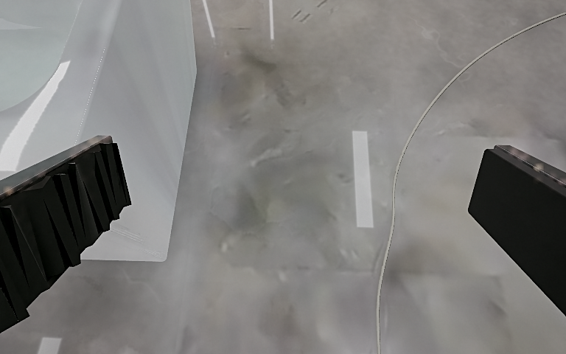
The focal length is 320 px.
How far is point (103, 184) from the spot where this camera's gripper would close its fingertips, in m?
0.049

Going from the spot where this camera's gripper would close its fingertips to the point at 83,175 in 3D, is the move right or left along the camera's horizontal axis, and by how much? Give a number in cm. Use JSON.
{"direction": "left", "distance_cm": 4.9}

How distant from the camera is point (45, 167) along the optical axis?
0.218 ft

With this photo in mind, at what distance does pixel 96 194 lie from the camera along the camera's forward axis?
0.253 ft

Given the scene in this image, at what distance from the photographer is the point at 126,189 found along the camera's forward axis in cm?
9.0

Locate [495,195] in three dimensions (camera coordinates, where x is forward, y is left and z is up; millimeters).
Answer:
(78, -52, -5)

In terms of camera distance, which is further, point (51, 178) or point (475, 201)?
point (475, 201)

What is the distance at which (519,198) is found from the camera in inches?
2.73

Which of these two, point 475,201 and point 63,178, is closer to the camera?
point 63,178

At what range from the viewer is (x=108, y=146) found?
0.080 m

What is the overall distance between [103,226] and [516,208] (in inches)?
3.79

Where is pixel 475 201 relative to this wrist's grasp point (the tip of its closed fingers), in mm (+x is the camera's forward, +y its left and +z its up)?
(-3, -48, -7)

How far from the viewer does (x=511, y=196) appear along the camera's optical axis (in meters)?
0.072

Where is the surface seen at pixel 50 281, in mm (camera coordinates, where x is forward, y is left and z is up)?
(64, 46, -21)

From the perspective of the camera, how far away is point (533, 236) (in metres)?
0.065

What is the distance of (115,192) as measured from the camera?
8.5 cm

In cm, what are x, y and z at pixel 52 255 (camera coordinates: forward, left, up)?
(6.3, 4.5, -1.5)

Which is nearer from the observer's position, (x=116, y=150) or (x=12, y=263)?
(x=12, y=263)

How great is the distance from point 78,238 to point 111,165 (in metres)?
0.020

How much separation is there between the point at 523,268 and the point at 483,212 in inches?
0.71

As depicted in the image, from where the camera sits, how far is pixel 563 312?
0.057m

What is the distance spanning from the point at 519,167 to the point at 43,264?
0.101 meters
